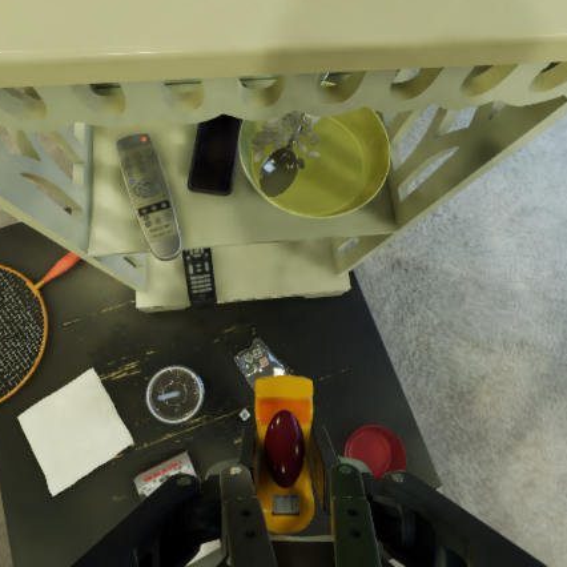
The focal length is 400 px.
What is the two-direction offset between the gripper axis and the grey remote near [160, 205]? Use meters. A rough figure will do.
left 0.12; up 0.14

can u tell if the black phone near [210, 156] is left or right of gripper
left

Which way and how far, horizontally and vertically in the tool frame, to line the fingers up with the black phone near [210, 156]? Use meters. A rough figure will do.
left 0.07; up 0.20

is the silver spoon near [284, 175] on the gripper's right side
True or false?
True

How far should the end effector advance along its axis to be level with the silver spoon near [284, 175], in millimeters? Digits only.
298

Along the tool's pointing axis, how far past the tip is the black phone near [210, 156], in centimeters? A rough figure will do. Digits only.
29

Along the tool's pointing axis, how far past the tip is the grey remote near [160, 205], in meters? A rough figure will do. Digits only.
0.26

